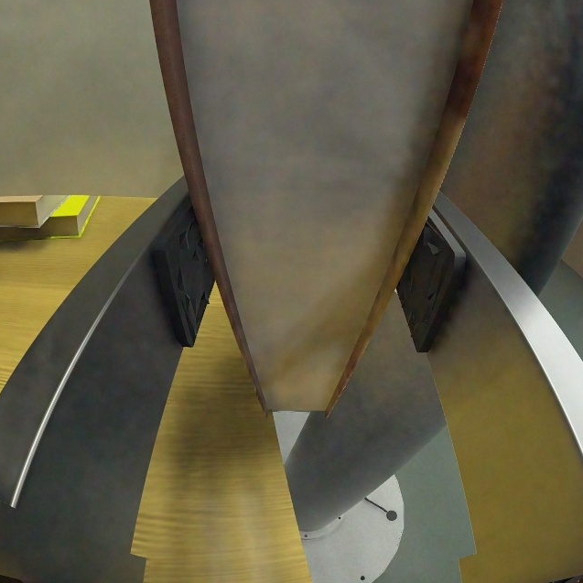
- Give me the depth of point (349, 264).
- 7.0 cm
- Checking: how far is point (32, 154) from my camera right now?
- 21.1 cm
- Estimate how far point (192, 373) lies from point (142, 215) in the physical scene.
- 26.7 cm
